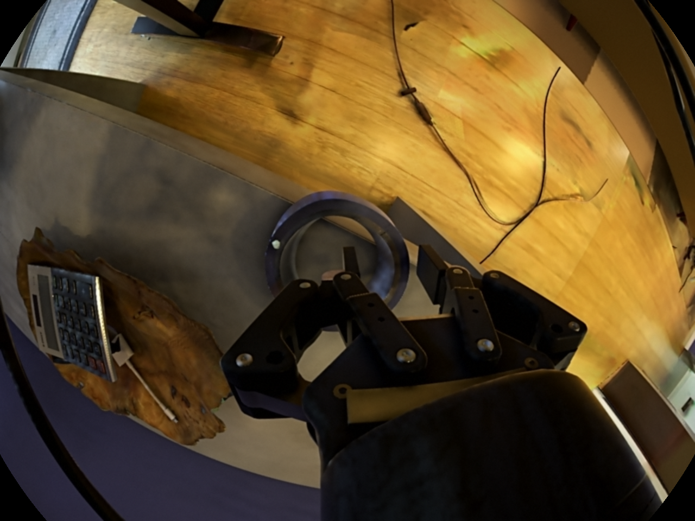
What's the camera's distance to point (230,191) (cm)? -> 17.6
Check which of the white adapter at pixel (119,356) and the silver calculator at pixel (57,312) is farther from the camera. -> white adapter
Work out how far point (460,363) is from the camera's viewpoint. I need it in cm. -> 7.5
